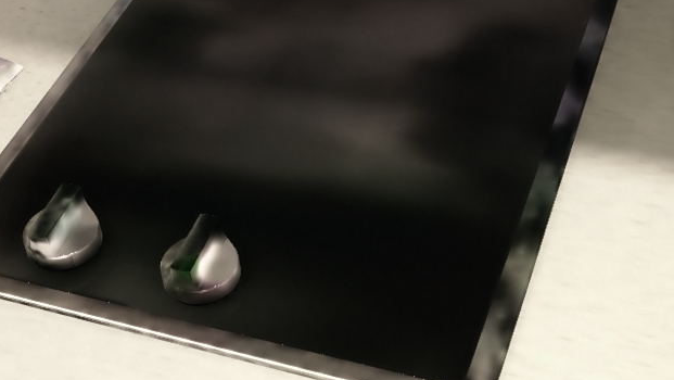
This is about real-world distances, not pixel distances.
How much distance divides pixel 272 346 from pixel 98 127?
19.7cm

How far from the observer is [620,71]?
0.78 m

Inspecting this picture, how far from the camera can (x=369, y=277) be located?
674 millimetres

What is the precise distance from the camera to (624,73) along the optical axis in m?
0.78

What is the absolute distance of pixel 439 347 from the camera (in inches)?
25.17

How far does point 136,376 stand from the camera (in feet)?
2.12

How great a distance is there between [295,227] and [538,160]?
139 millimetres

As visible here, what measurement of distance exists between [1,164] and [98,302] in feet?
0.41

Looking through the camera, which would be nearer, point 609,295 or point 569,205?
point 609,295

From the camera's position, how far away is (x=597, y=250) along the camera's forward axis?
684 mm

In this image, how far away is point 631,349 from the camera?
63.7 centimetres

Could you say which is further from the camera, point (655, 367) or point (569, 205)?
point (569, 205)

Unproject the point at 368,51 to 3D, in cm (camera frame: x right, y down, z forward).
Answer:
(1.9, -8.3, 80.3)

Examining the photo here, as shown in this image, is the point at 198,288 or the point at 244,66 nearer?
the point at 198,288

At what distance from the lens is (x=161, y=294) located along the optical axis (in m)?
0.68

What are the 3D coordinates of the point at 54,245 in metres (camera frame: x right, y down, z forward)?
(-0.143, 0.028, 0.679)

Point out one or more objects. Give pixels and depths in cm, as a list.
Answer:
- hob knob (75, 230): 69.1 cm

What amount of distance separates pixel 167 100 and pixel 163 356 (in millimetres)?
186
